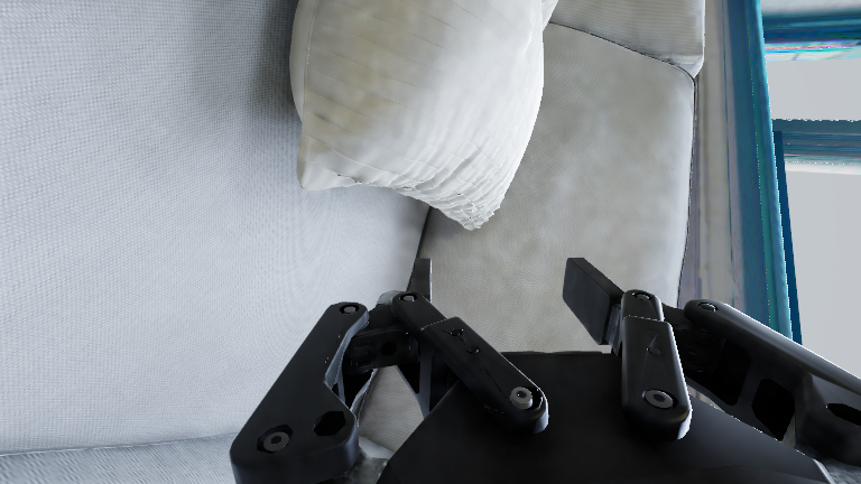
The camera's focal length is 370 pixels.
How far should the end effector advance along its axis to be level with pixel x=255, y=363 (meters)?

0.065 m

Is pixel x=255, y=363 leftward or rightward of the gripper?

Left

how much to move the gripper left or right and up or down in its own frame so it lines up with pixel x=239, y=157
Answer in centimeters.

Left: 13.9 cm and up: 4.5 cm

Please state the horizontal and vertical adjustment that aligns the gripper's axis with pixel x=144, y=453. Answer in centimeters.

Left: 19.8 cm and down: 11.7 cm

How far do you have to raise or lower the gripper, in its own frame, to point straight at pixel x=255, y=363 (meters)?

Down: 0.102 m

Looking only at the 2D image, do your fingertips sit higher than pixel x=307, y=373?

Yes

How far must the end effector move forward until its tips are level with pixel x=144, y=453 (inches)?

0.2 in

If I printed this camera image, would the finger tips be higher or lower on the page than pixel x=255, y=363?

Higher

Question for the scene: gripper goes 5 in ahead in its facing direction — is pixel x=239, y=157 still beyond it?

No

